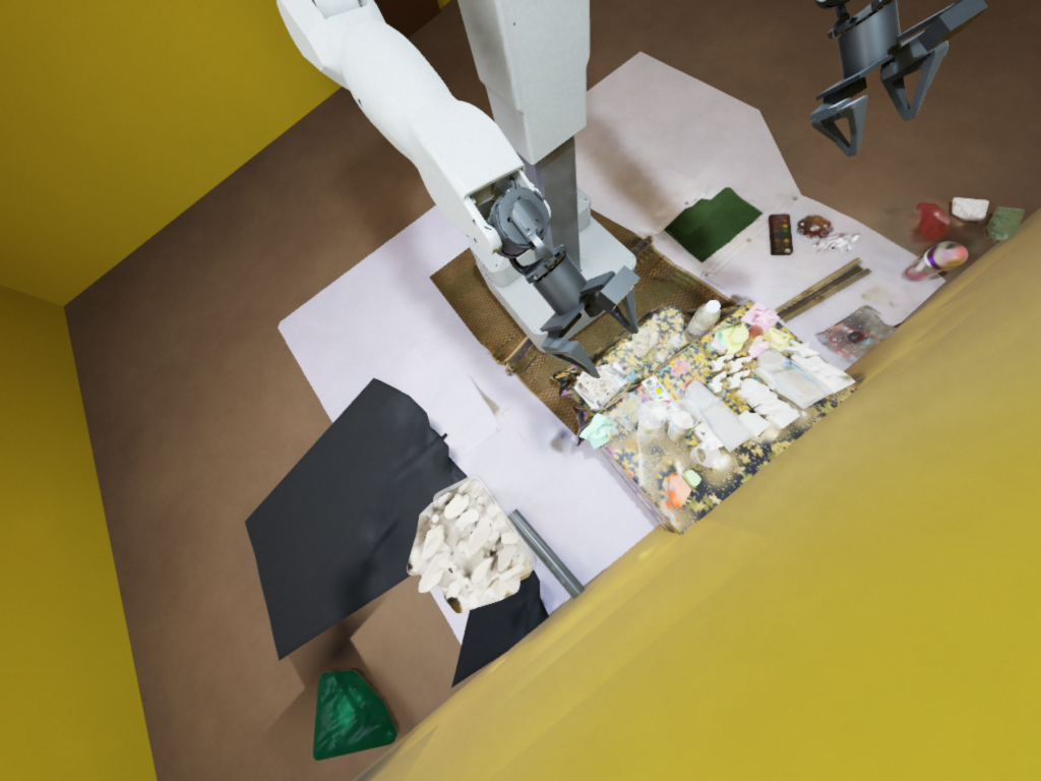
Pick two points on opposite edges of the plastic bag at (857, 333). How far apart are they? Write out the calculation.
Physical span ≈ 14.8 cm
Edge pixels: (847, 317), (868, 350)
Span in the image = √((868 - 847)² + (350 - 317)²) = 39 px
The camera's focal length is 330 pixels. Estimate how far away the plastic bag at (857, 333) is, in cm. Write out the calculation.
Depth = focal length · physical span / span in the image = 330 · 14.8 / 39 = 125.2 cm
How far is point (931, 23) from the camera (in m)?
0.385
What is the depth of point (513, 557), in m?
1.057
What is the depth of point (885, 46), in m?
0.439
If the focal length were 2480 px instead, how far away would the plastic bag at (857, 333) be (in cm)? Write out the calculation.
Depth = focal length · physical span / span in the image = 2480 · 14.8 / 39 = 941.1 cm
